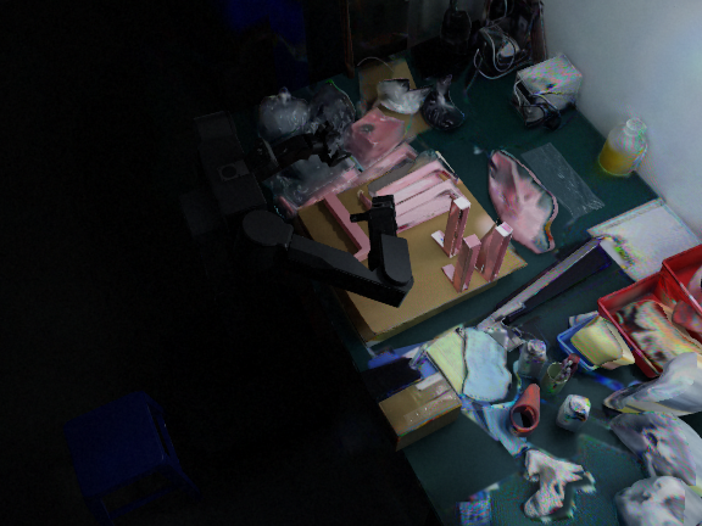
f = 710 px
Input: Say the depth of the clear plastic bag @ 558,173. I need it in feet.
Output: 8.7 feet
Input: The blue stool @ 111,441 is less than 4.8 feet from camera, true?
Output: no
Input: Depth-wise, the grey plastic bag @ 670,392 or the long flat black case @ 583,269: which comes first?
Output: the grey plastic bag
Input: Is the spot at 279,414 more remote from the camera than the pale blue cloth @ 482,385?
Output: yes
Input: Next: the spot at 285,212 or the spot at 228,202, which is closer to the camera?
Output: the spot at 228,202
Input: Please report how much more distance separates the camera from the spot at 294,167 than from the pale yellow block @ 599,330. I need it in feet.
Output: 1.4 feet
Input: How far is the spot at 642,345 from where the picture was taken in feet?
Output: 7.4 feet
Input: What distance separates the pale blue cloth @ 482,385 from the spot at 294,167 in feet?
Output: 3.5 feet
